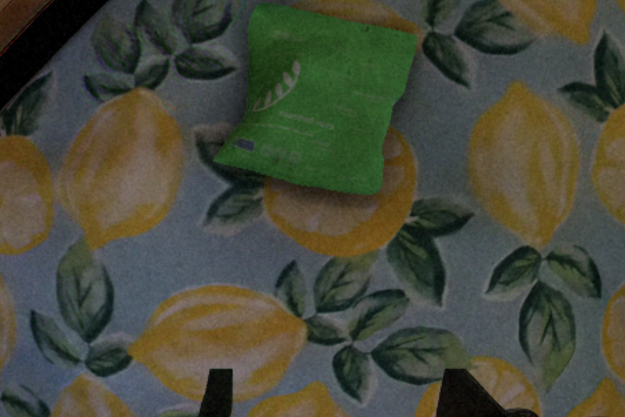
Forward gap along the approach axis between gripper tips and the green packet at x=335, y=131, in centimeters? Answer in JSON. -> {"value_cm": 10.2}
